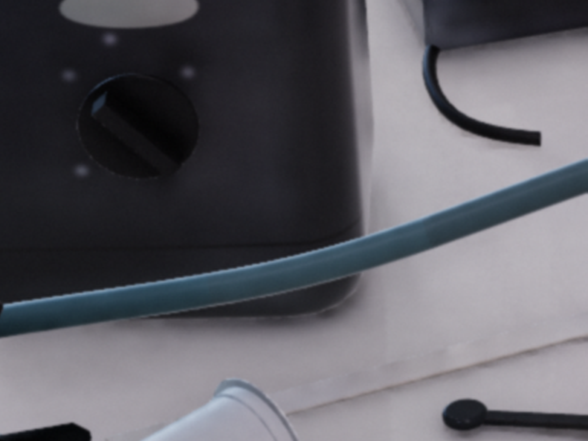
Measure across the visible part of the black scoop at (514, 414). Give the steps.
Actual size: about 4.1 cm
Endpoints: (441, 414), (577, 414)
Apparent size = 577 - 441 = 136 px
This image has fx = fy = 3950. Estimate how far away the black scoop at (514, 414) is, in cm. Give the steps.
Distance from the camera = focal length * actual size / apparent size = 3950 * 4.1 / 136 = 119.1 cm
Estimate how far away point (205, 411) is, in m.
1.158
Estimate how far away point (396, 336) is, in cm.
125.0
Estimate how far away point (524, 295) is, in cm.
126.2
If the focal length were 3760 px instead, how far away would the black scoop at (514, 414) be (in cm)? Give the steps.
Distance from the camera = focal length * actual size / apparent size = 3760 * 4.1 / 136 = 113.4 cm
